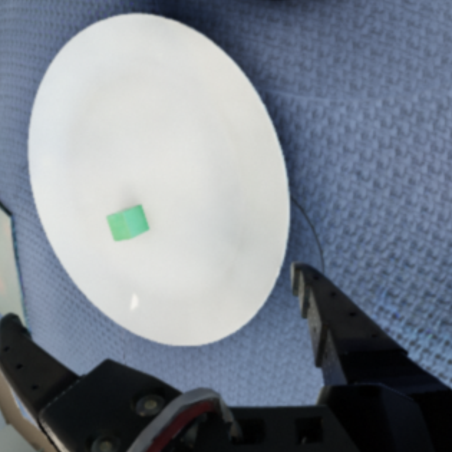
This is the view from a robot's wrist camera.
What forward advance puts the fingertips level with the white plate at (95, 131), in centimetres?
Approximately 16.1 cm.
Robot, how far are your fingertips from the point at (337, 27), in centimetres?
Around 13.0 cm, I'd say.
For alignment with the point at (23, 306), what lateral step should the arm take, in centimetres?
Roughly 30.0 cm left for the point at (23, 306).
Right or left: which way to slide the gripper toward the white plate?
My answer: left.
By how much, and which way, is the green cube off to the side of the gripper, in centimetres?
Maybe 8.7 cm left.
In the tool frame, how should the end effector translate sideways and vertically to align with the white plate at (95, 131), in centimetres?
It's 11.8 cm left and 1.7 cm up in the gripper's frame.
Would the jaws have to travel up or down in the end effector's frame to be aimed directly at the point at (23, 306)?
For pointing at the point at (23, 306), the required vertical shift in the gripper's frame is down.
